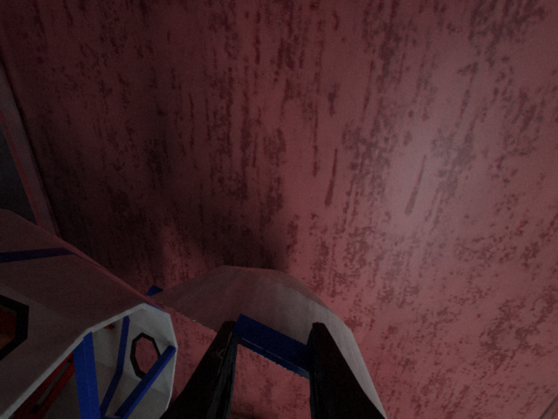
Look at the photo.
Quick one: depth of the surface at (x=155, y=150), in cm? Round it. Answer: It's about 29 cm away.
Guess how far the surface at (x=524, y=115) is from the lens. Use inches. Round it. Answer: Roughly 8 in from the viewpoint.
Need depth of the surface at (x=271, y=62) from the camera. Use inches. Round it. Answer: The depth is 9 in.
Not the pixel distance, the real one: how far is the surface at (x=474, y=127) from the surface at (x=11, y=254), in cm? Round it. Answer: Around 39 cm, point to point.
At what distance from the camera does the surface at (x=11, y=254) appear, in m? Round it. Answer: Somewhere near 0.17 m.
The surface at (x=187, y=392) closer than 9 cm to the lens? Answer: Yep
